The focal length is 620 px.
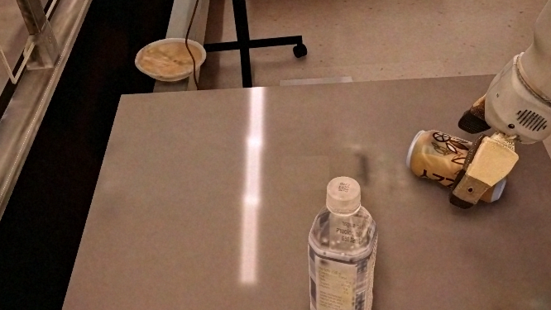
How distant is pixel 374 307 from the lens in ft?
2.26

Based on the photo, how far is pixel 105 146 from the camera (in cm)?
150.8

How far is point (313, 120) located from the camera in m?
0.92

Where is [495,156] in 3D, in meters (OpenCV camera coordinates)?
(0.246, 0.002, 0.700)

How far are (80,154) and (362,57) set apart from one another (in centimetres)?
146.3

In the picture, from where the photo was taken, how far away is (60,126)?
1231mm

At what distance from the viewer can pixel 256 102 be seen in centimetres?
96.3

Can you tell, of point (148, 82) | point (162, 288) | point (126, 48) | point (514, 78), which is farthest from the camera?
point (148, 82)

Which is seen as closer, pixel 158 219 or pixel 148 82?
pixel 158 219

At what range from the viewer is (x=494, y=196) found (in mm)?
757

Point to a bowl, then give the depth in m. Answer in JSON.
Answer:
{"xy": [152, 59], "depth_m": 1.845}

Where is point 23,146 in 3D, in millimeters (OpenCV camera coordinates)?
(-422, -14, 1038)

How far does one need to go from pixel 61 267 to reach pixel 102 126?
0.41 metres

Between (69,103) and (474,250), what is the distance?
88.8 cm

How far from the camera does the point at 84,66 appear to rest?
1.39 metres

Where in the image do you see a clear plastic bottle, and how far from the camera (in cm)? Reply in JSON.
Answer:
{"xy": [340, 236], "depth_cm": 56.2}

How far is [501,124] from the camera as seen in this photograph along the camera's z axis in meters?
0.68

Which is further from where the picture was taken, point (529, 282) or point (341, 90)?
point (341, 90)

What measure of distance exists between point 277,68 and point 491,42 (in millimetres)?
876
